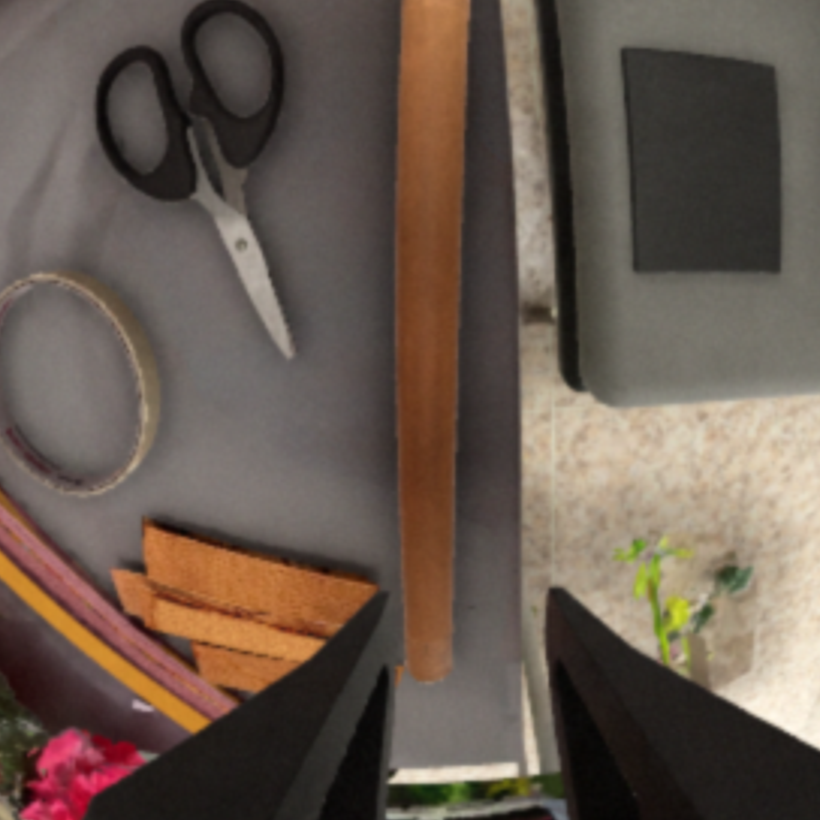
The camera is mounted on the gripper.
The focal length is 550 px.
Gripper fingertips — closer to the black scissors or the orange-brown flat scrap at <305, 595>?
orange-brown flat scrap
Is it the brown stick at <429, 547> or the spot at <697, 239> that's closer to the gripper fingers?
brown stick at <429, 547>
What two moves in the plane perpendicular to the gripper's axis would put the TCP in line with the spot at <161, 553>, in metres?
left by 0.11, down by 0.03
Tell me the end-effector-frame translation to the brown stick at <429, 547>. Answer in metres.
left by 0.01, down by 0.02, forward by 0.06
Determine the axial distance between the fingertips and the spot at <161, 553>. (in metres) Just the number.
0.06
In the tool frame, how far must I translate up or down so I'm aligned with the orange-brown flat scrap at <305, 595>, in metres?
down by 0.05
